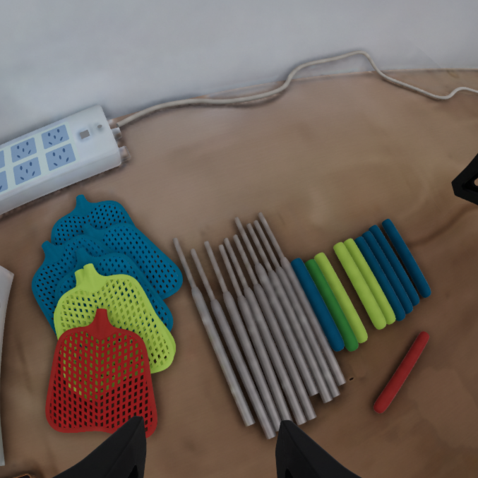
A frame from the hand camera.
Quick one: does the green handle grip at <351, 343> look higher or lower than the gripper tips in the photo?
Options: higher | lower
higher

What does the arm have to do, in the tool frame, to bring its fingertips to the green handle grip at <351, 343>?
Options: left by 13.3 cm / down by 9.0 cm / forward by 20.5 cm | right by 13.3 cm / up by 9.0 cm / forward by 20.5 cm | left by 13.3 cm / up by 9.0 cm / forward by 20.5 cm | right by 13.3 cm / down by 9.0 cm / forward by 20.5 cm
right by 13.3 cm / down by 9.0 cm / forward by 20.5 cm

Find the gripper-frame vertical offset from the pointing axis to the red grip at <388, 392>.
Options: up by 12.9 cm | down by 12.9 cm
down by 12.9 cm

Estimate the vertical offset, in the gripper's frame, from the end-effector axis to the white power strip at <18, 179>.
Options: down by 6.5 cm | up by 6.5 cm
up by 6.5 cm

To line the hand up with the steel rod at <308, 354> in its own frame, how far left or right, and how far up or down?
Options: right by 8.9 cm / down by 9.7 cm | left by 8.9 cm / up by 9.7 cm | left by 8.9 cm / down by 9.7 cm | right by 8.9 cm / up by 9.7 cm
right by 8.9 cm / down by 9.7 cm

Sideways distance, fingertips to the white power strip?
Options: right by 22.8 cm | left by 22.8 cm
left by 22.8 cm

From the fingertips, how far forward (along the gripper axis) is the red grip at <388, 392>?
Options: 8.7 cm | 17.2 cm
17.2 cm

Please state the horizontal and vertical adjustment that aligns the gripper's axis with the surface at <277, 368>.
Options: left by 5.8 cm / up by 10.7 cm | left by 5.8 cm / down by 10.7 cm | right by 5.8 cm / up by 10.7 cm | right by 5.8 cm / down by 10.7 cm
right by 5.8 cm / down by 10.7 cm

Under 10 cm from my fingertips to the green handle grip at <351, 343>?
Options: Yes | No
No

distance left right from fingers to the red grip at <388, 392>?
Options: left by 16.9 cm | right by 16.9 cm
right by 16.9 cm

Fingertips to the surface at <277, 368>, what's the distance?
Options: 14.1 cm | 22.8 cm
22.8 cm

